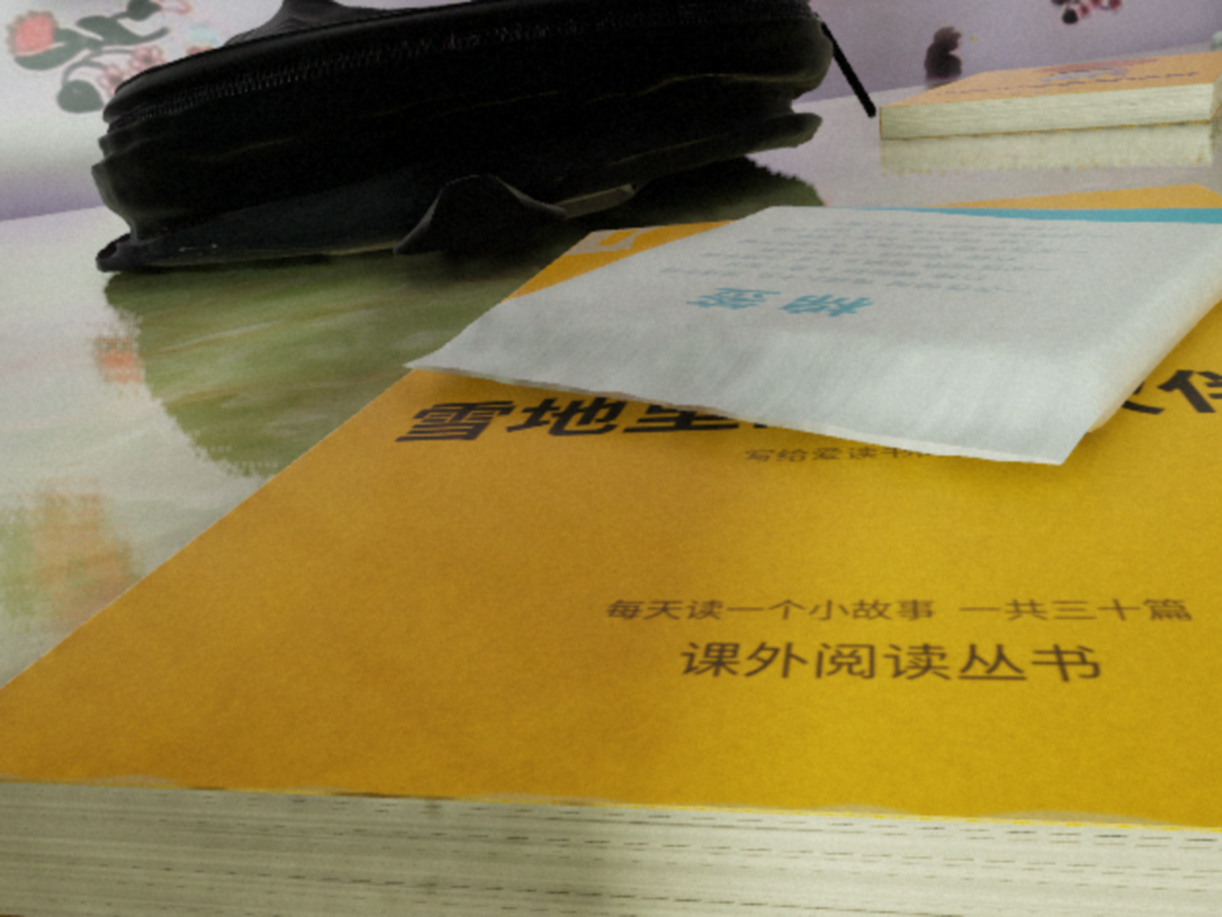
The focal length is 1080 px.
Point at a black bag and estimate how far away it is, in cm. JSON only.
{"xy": [345, 166], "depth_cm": 31.8}
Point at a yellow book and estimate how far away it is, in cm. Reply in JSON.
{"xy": [1073, 106], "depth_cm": 47.0}
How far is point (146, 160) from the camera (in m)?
0.32
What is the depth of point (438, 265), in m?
0.33
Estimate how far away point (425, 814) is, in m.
0.07
